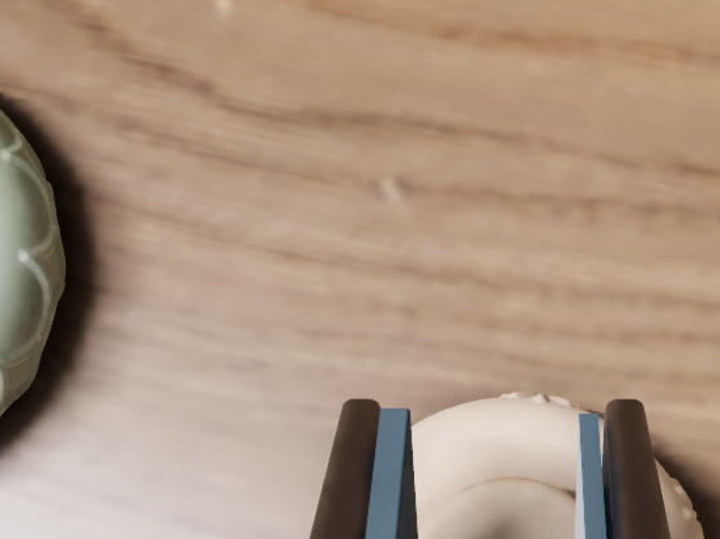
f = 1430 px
Give the depth of the point at (562, 140) relative to the camera. Roughly is fine. around 8 inches
Depth estimate for the point at (633, 64), please. Roughly is fine. around 8 inches
10 inches: is the point at (209, 435) farther than that from the camera? no
Tell me the distance between the camera and the point at (556, 90). Roughly is fine. around 8 inches
what is distance of the point at (333, 448) to the camera
Roughly is fine. around 6 inches
Say which is nearer to the lens: the point at (606, 475) or the point at (305, 411). the point at (606, 475)
